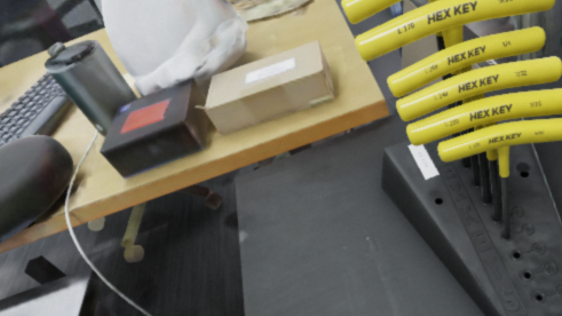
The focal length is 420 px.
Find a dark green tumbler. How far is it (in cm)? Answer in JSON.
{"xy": [86, 78], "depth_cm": 58.4}
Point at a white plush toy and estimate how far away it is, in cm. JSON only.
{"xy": [152, 8], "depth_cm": 54.5}
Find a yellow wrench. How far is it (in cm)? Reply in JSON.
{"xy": [467, 113], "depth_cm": 26.4}
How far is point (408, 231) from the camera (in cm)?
38.6
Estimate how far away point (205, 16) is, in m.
0.560
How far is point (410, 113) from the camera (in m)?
0.278
